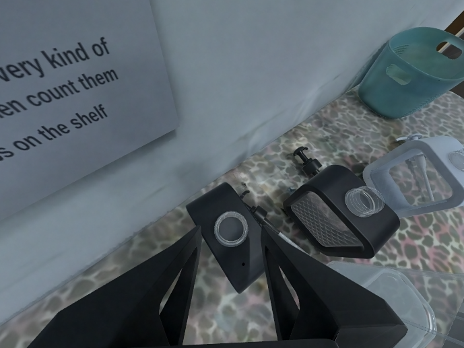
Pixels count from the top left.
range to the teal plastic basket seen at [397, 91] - 31.6 centimetres
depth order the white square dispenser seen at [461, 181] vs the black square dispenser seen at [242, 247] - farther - the white square dispenser
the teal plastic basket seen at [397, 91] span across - 16.2 centimetres
